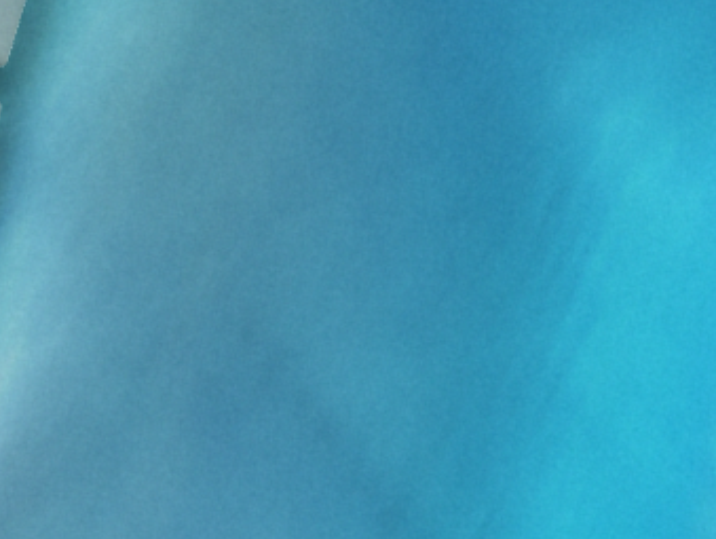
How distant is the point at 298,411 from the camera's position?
807 mm

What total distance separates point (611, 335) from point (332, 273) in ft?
0.183

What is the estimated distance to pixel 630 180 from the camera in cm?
78.9

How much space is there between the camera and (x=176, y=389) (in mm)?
826

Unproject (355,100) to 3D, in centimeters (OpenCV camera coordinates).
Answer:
(0.0, -2.2, 83.6)

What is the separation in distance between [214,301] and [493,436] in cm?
6.5

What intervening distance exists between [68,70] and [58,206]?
2.6cm

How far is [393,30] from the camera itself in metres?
0.839

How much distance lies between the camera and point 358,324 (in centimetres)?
80.9

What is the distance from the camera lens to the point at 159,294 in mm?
840

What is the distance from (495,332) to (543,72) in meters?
0.041

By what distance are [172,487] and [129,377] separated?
24 mm

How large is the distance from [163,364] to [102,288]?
23 millimetres

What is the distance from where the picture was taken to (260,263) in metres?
0.829

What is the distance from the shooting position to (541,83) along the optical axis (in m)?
0.812

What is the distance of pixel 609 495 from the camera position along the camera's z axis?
759 mm

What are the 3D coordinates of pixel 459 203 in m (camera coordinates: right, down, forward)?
(0.013, -0.008, 0.809)

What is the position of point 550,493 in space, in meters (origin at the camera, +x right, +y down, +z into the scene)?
(0.023, 0.027, 0.766)
